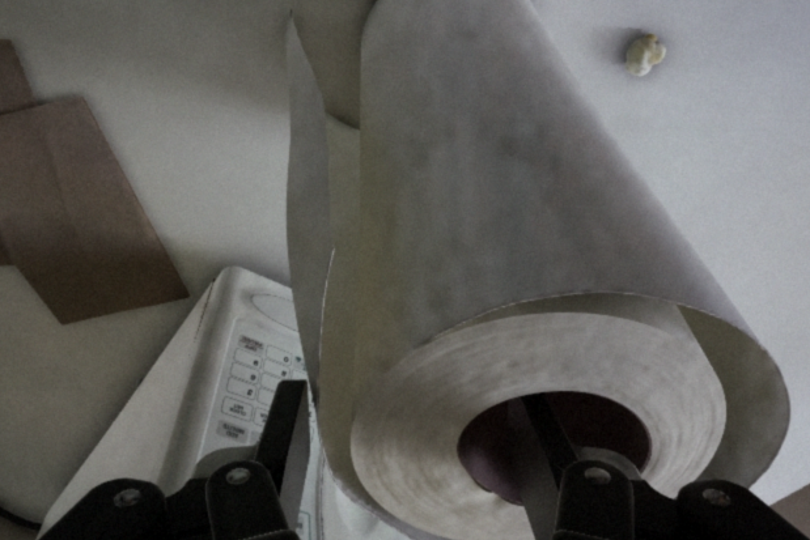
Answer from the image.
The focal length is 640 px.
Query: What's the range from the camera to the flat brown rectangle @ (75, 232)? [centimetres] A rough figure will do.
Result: Roughly 44 centimetres from the viewpoint.
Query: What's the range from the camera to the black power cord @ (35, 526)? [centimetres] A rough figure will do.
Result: Roughly 66 centimetres from the viewpoint.
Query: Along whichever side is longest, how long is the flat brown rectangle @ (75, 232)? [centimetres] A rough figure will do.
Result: It measures roughly 16 centimetres.
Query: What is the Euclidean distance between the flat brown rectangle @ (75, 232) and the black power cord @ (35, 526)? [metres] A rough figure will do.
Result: Estimated: 0.39 metres.
